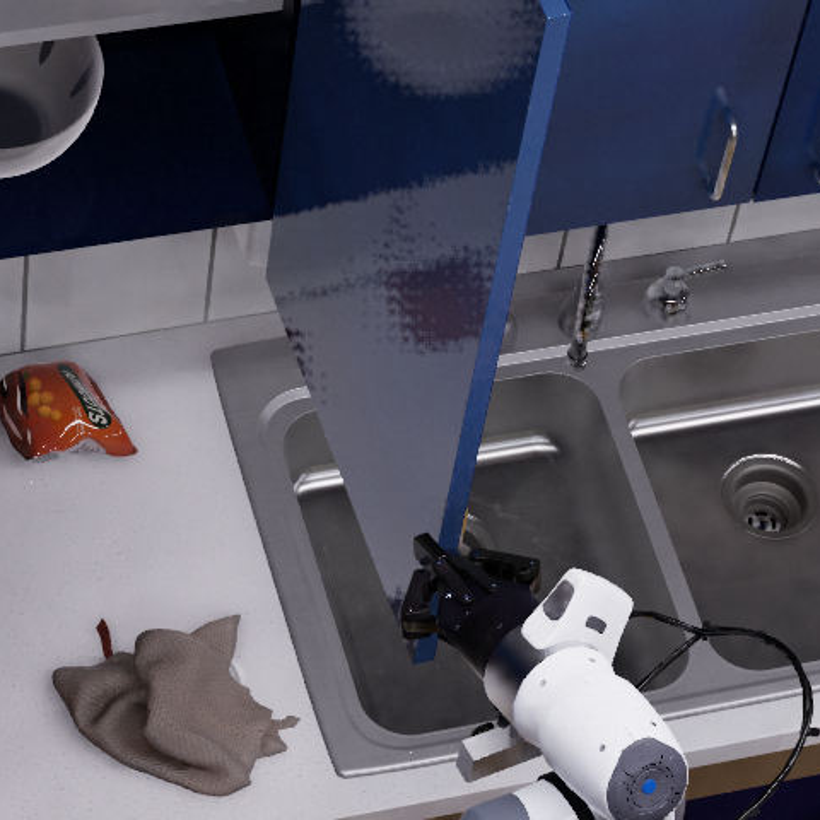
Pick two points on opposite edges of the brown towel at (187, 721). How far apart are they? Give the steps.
Real size ≈ 18.7 cm
Edges: (137, 635), (229, 794)
Size in the image = √((229 - 137)² + (794 - 635)²) = 184 px
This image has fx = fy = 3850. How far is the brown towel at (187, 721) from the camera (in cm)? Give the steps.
Depth = focal length · real size / size in the image = 3850 · 18.7 / 184 = 391.3 cm
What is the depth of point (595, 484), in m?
4.261
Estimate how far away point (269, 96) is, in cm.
340.2
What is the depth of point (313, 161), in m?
3.283
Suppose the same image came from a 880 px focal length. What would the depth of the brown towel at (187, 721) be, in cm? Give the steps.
Depth = focal length · real size / size in the image = 880 · 18.7 / 184 = 89.4 cm
